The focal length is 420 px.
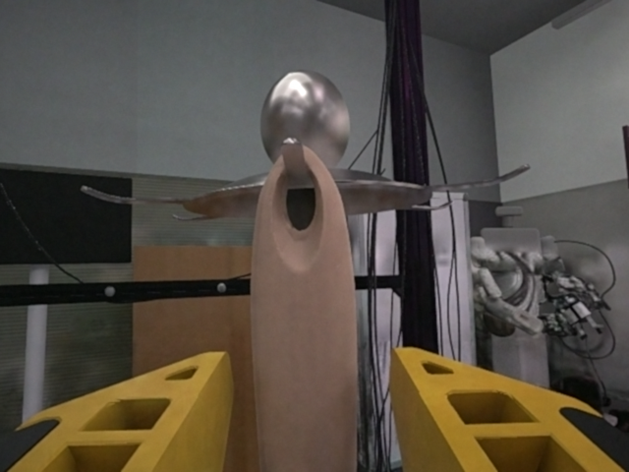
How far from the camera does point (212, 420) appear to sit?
0.083 metres

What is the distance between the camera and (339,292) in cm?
9.1

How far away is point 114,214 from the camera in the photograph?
68.09 inches

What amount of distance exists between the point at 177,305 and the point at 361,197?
5.324 ft

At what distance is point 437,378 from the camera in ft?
0.254

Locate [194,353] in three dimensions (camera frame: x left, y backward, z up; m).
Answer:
(0.470, -1.645, -0.458)

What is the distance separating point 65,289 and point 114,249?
88.6cm

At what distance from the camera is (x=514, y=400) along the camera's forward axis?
7.0 centimetres

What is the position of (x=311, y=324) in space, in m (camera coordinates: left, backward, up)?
(0.001, -0.088, -0.019)

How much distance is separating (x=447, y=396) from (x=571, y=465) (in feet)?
0.067

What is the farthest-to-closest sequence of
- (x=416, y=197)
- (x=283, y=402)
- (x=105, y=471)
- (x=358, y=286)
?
1. (x=358, y=286)
2. (x=416, y=197)
3. (x=283, y=402)
4. (x=105, y=471)

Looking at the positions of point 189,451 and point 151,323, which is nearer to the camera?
point 189,451

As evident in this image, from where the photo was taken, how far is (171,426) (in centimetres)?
6.5

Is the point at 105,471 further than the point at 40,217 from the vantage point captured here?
No

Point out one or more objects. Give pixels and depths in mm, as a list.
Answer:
- brown slotted spoon [310,265]: 89 mm

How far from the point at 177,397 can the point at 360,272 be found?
6.294 feet

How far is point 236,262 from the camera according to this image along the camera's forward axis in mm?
1786

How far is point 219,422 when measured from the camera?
0.088 m
